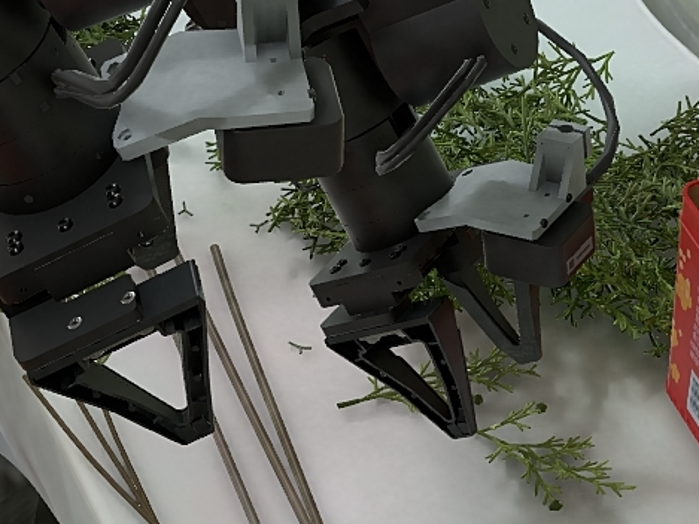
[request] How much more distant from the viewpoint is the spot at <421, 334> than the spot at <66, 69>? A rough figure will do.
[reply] 0.4 meters
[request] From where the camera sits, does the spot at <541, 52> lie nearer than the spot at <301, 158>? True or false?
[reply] false
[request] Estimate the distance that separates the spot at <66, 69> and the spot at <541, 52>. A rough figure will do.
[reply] 0.7 meters
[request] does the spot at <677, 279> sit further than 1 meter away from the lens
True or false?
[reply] true
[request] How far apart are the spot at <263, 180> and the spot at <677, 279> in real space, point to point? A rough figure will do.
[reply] 0.5 meters
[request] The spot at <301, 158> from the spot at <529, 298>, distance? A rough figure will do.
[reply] 0.5 meters
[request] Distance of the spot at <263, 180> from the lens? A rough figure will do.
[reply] 1.1 meters
